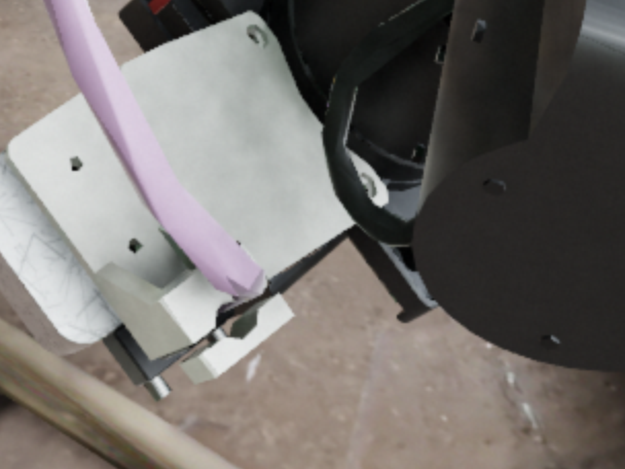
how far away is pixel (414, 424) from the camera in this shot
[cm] 45
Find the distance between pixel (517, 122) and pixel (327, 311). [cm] 27
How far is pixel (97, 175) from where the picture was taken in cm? 29
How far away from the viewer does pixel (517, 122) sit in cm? 22
